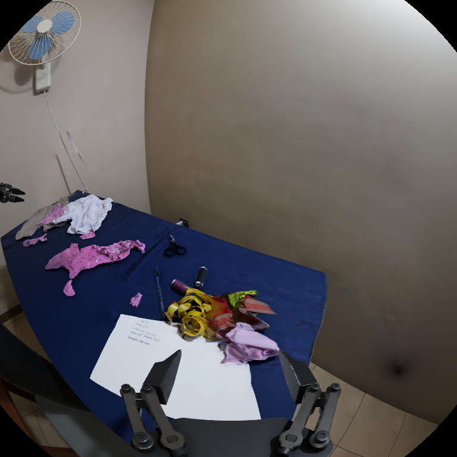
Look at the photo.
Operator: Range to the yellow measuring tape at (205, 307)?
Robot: The camera is 38.9cm from the yellow measuring tape.
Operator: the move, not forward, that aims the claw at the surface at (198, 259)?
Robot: Translate 8.5cm left and 3.3cm up.
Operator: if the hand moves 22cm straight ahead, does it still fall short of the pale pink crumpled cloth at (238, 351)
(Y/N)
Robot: N
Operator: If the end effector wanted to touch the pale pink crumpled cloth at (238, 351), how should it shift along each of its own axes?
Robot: Move 1.8cm right, 11.2cm down and 16.1cm forward.
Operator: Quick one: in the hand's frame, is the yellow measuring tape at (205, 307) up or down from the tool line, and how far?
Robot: You'd move 4.8cm down.
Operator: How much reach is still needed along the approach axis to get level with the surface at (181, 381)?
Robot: About 11.7cm.
